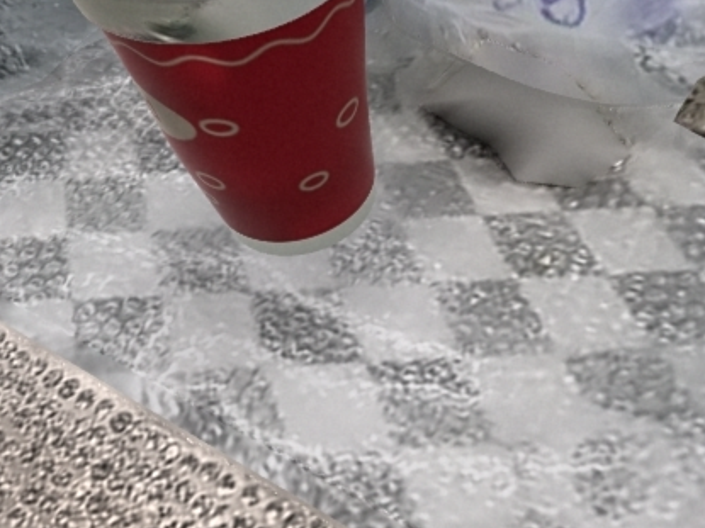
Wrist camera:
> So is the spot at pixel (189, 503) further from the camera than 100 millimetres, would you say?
Yes.
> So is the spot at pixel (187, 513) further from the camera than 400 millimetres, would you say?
No.
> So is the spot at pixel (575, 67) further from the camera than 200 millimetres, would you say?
Yes.
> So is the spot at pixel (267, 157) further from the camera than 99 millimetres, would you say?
Yes.
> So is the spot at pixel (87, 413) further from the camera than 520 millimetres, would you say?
No.
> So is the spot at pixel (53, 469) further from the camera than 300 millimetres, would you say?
No.
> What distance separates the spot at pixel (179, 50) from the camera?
190 millimetres.
